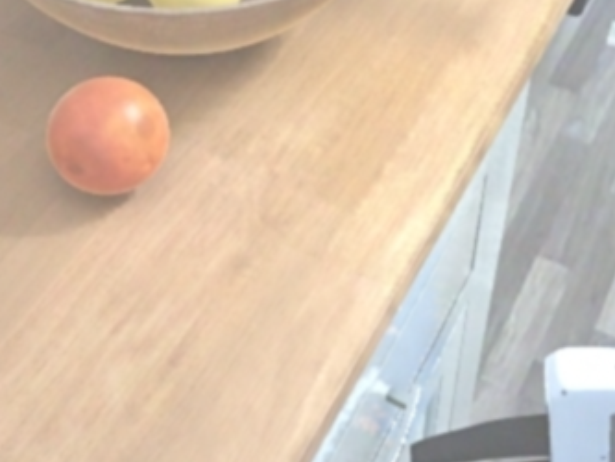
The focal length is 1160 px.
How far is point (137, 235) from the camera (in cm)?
79.2
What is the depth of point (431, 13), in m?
1.002
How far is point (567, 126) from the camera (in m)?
2.248
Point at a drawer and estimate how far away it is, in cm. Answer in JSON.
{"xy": [436, 303], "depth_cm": 94.1}
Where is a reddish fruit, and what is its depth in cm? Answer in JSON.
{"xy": [122, 135], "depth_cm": 76.9}
